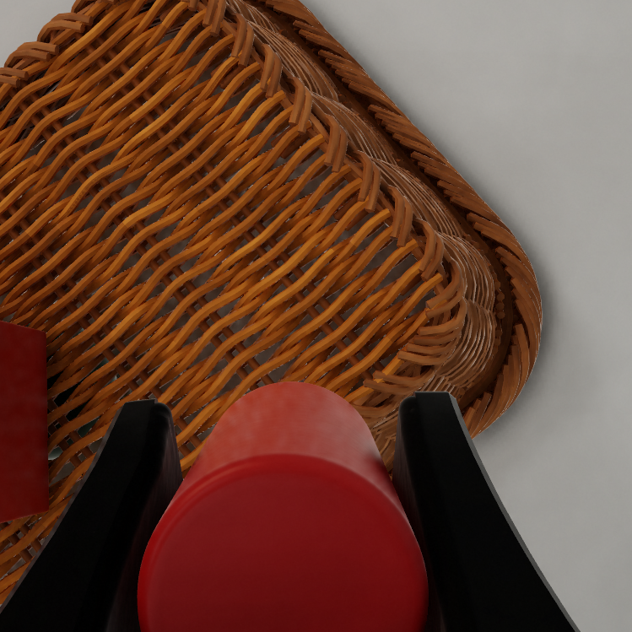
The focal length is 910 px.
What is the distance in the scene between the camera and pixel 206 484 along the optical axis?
83 mm

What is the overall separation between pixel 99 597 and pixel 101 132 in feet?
0.614

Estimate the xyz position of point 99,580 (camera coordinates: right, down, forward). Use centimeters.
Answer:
(-2.0, 2.4, 8.4)

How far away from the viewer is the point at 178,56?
0.823 feet

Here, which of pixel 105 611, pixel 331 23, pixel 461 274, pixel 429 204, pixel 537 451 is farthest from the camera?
pixel 331 23

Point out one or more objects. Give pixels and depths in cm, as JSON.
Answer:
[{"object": "brown wicker basket", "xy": [472, 307], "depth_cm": 24.9}, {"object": "red cylinder", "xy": [311, 535], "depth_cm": 8.3}]

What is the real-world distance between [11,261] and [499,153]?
160mm

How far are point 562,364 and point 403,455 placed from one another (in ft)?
0.668

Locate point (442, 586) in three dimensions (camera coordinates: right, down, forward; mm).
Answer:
(12, 25, 84)

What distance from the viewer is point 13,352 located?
22.1 centimetres

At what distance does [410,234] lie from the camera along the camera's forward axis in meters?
0.237

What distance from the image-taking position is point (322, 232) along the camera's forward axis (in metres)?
0.239

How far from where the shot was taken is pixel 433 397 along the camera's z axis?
10.8cm

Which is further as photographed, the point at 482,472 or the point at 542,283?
the point at 542,283

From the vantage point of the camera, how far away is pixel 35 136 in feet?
0.820

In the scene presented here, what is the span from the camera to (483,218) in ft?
0.944

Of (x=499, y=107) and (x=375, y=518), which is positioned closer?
(x=375, y=518)
